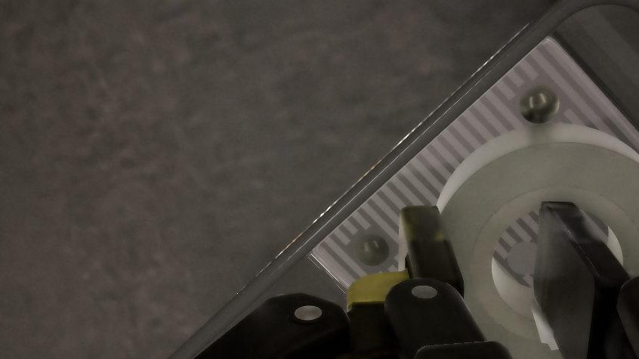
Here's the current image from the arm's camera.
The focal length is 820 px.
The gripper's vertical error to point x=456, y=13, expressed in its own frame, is 1.7 inches up.
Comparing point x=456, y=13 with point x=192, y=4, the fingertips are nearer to point x=456, y=13.
